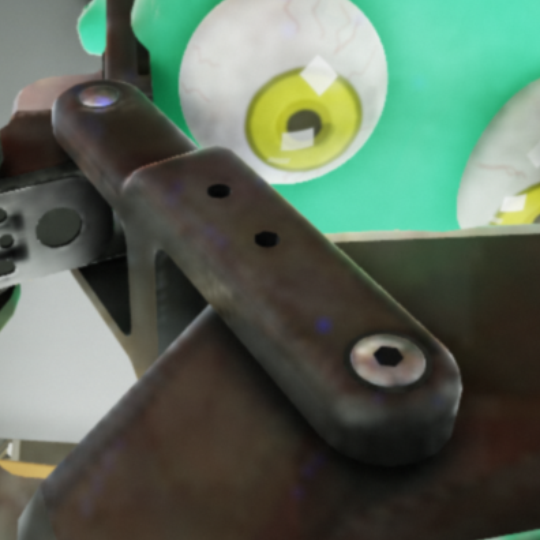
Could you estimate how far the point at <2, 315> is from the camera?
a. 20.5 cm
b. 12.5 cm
b. 12.5 cm
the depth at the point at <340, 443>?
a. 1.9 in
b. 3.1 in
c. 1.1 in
b. 3.1 in
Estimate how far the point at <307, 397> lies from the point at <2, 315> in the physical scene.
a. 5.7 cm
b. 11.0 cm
a. 5.7 cm
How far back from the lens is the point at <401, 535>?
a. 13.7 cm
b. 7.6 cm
b. 7.6 cm
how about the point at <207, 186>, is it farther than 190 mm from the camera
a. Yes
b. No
b. No
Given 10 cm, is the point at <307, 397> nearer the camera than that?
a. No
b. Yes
b. Yes
